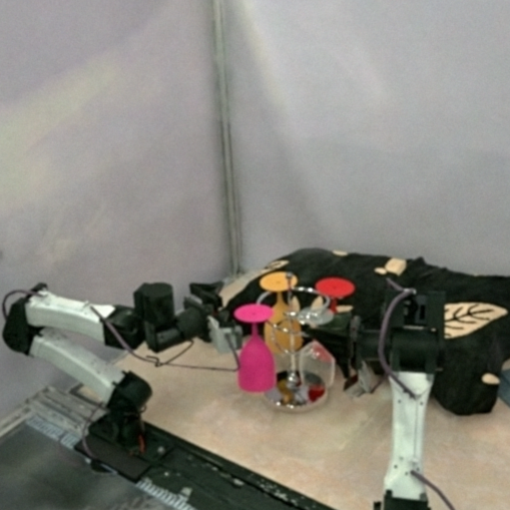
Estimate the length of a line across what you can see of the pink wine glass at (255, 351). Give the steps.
Real size ~ 18.2 cm
Opposite edges: (253, 304), (257, 392)
Apparent size = sqrt((257 - 253)**2 + (392 - 304)**2) = 88 px
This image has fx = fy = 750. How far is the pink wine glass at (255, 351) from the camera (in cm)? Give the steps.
Distance from the camera = focal length * real size / apparent size = 750 * 18.2 / 88 = 155.1 cm
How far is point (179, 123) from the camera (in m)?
1.916
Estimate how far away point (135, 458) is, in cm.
152.0
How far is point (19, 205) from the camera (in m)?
1.590
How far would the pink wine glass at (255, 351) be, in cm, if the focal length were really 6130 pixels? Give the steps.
Distance from the camera = focal length * real size / apparent size = 6130 * 18.2 / 88 = 1267.8 cm
